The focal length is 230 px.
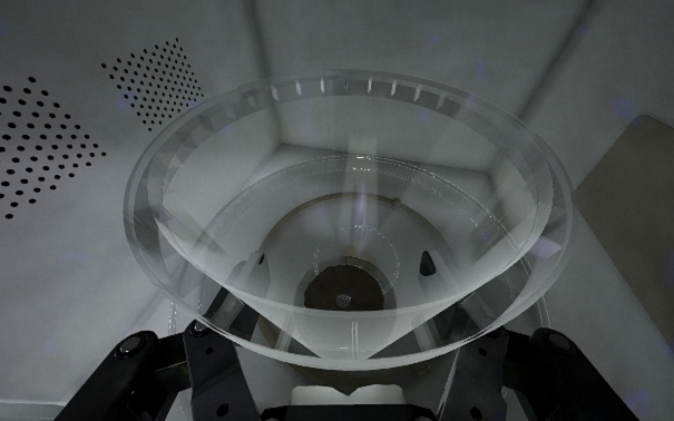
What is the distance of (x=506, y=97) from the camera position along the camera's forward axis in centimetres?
21.1

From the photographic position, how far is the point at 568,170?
15.4 centimetres

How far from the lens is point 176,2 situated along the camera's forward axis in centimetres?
14.9

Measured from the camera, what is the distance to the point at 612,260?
0.11 m

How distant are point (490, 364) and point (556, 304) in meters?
0.13

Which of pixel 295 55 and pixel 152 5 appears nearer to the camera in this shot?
pixel 152 5

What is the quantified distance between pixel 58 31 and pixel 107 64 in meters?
0.02

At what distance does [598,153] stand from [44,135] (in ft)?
0.96

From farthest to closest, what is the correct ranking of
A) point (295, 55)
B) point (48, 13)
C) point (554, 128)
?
point (295, 55), point (554, 128), point (48, 13)

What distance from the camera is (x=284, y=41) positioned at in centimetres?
22.7

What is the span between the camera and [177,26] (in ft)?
0.50

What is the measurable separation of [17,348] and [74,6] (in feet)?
0.51

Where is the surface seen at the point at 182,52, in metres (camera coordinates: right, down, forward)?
(-0.105, -0.108, 0.159)

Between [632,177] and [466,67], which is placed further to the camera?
[466,67]

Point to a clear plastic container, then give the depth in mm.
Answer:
(354, 255), 180 mm

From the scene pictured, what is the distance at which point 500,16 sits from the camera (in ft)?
0.57

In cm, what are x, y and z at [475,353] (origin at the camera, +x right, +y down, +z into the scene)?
(4.2, 4.3, 6.6)

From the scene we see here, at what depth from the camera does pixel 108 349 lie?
0.15m
